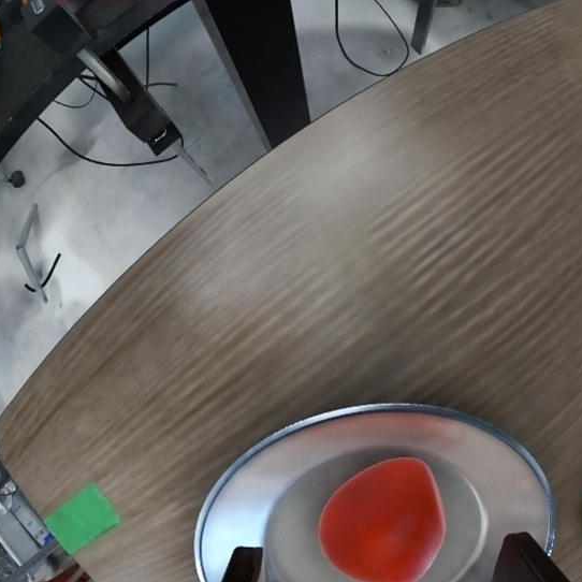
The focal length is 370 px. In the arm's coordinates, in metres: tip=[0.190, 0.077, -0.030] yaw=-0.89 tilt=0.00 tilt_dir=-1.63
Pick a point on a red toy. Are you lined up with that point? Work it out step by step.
Red toy: at (407, 523)
Spot straight below the gripper: (381, 548)
Error right in the picture ≈ 0.008 m
Error up in the picture ≈ 0.007 m
Picture right, in the arm's axes = (cos(yaw), sin(yaw)) = (cos(-0.89), sin(-0.89)) = (0.629, -0.777)
Picture up, in the arm's axes = (-sin(yaw), cos(yaw)) = (0.777, 0.629)
Move = error right · picture right + error up · picture up = 0.008 · (0.629, -0.777) + 0.007 · (0.777, 0.629) = (0.010, -0.002) m
Goal = tip + move = (0.190, 0.077) + (0.010, -0.002) = (0.200, 0.075) m
Distance to move = √(0.010² + (-0.002)²) = 0.010 m
Lined up (within 0.02 m)? 0.010 < 0.02, so yes
